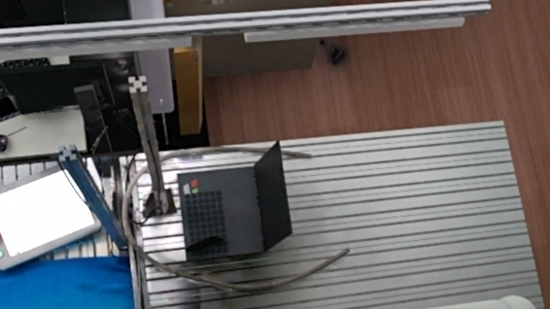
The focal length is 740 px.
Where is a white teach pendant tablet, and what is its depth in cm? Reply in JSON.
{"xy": [40, 207], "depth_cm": 213.5}
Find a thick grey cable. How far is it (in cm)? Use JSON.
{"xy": [151, 259], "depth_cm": 210.7}
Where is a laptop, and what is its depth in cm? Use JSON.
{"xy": [232, 230], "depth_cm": 216.8}
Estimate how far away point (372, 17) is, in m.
1.554
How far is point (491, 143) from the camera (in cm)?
239.7
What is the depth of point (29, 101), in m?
2.187
